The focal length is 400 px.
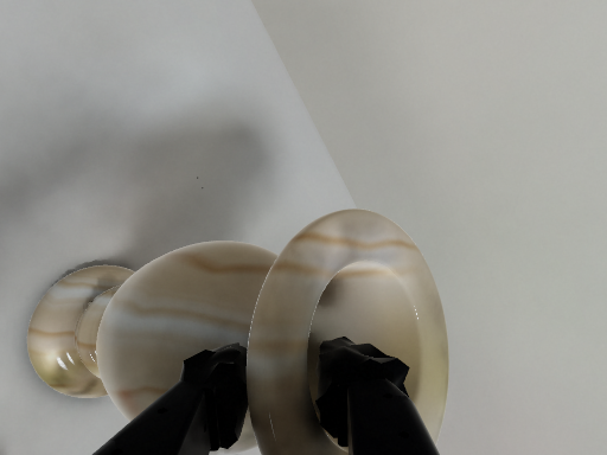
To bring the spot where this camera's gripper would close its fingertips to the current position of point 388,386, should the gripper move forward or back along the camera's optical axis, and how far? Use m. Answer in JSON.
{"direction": "back", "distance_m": 0.022}

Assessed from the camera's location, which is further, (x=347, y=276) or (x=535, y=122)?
(x=535, y=122)

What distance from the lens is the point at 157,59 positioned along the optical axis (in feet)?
0.944

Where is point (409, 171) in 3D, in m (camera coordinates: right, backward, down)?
(0.193, -0.720, -0.102)

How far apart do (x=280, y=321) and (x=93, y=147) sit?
8.82 inches

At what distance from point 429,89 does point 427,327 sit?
1.959 feet

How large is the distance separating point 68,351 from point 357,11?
639mm

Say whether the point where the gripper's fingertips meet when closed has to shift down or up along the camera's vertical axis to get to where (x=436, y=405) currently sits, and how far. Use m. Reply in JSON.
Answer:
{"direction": "down", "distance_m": 0.018}

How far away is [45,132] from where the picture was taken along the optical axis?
23.1 cm

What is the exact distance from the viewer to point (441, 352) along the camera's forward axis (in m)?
0.117

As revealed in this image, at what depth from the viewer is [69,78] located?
0.801 feet

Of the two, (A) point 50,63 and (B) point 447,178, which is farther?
(B) point 447,178

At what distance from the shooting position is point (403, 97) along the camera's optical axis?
664mm

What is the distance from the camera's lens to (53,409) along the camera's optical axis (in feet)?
0.706

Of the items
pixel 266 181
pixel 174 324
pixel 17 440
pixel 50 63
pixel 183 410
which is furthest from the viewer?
pixel 266 181

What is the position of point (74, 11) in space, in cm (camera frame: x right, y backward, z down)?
(-14.6, -25.2, -13.7)

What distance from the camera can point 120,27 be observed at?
272 millimetres

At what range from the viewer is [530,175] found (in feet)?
1.979

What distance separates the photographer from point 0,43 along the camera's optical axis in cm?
22.2

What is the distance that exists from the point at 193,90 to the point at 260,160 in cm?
7.7

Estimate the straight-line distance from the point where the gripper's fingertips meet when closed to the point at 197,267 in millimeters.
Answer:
50

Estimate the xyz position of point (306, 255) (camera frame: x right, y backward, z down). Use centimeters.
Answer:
(0.1, -8.5, 0.6)

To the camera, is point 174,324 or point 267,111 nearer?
point 174,324

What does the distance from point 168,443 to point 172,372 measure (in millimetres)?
51

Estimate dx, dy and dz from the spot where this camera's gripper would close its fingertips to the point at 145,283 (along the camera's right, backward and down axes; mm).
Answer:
(-55, -31, -14)

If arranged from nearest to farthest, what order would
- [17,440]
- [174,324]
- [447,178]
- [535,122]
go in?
[174,324], [17,440], [535,122], [447,178]

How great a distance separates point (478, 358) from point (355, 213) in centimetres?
85.2
